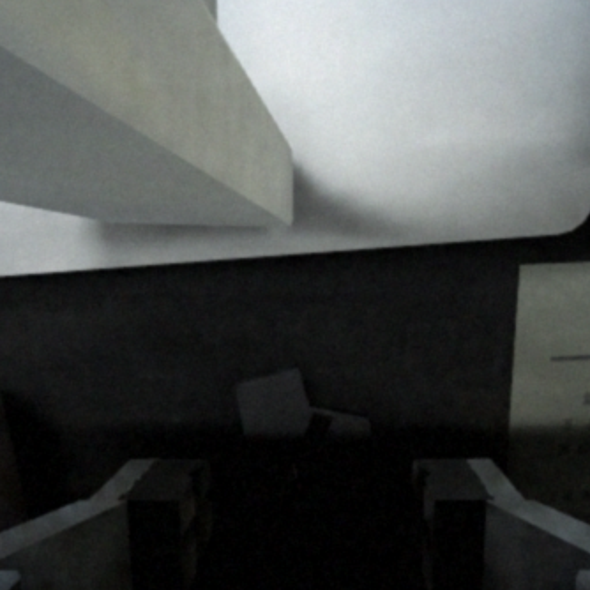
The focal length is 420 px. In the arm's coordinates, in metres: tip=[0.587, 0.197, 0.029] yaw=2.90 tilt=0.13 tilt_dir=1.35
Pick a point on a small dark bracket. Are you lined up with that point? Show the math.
Small dark bracket: at (272, 416)
Where the gripper would land: (313, 459)
Offset right in the image ≈ -0.009 m
Offset up in the image ≈ 0.012 m
Image right, in the arm's axes = (cos(yaw), sin(yaw)) = (cos(2.90), sin(2.90)) = (-0.971, 0.239)
Image up, in the arm's axes = (-sin(yaw), cos(yaw)) = (-0.239, -0.971)
Move = offset right * image right + offset up * image up = -0.009 * (-0.971, 0.239) + 0.012 * (-0.239, -0.971) = (0.006, -0.014) m
Target = tip + move = (0.587, 0.197) + (0.006, -0.014) = (0.593, 0.183) m
Length of the move = sqrt(0.006^2 + (-0.014)^2) = 0.015 m
Lined up (within 0.02 m)? 0.015 < 0.02, so yes
